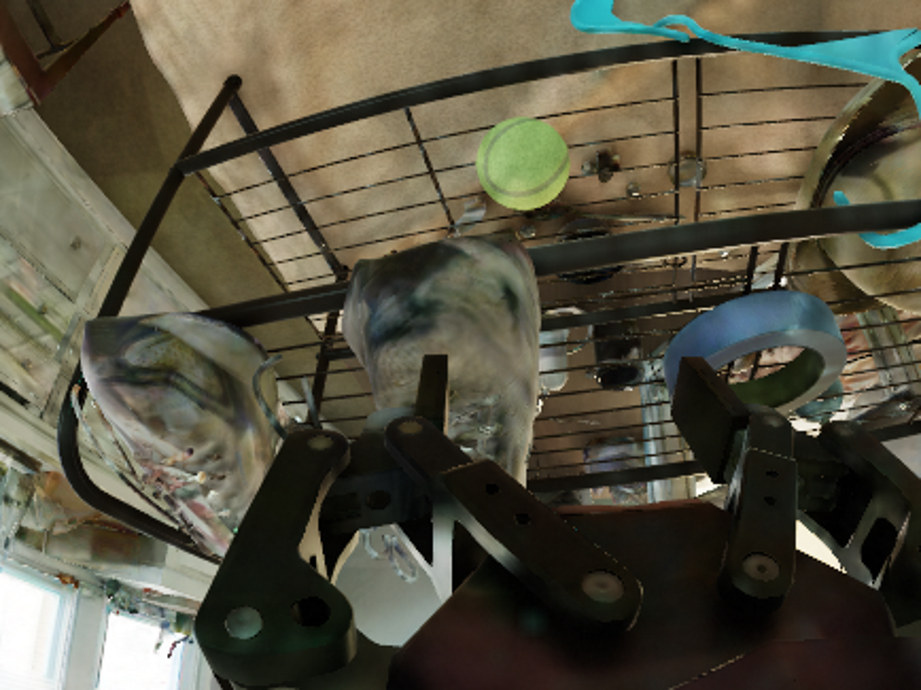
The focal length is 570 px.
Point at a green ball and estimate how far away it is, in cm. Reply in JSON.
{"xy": [516, 151], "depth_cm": 34.6}
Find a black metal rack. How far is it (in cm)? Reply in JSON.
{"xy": [406, 98], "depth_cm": 36.1}
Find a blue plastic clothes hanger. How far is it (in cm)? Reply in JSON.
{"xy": [597, 13], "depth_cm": 37.2}
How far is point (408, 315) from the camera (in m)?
0.192
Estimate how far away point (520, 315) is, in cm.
21.0
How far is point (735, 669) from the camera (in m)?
0.040
